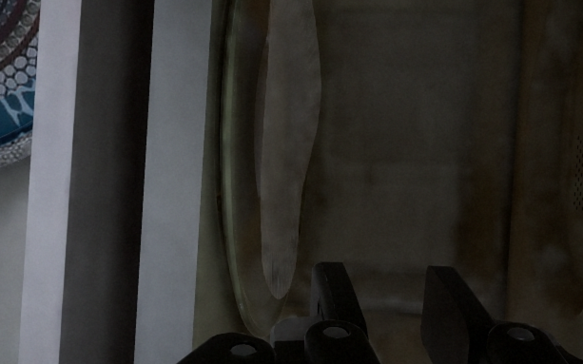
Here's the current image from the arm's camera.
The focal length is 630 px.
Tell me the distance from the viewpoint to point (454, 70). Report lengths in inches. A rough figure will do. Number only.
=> 23
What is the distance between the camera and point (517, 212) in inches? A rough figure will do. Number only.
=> 21
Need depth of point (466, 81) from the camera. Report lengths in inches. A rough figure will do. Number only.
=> 23
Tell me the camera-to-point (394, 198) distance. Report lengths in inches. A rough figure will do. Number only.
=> 23
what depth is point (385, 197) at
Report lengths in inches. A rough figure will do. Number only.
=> 23
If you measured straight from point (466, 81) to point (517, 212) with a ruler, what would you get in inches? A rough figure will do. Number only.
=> 5
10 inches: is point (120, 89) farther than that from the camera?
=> yes
